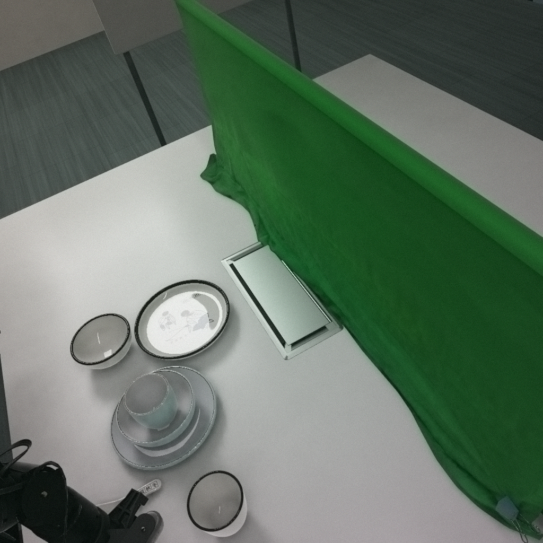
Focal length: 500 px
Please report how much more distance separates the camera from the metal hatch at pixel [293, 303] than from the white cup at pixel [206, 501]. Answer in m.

0.248

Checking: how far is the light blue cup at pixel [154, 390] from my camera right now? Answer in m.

0.824

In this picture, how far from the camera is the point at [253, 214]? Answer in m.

1.138

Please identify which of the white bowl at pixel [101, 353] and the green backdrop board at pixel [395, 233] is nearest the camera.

green backdrop board

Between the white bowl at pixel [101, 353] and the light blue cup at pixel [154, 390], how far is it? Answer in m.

0.183

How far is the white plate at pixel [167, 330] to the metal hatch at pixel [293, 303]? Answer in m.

0.243

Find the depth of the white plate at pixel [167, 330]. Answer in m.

0.951

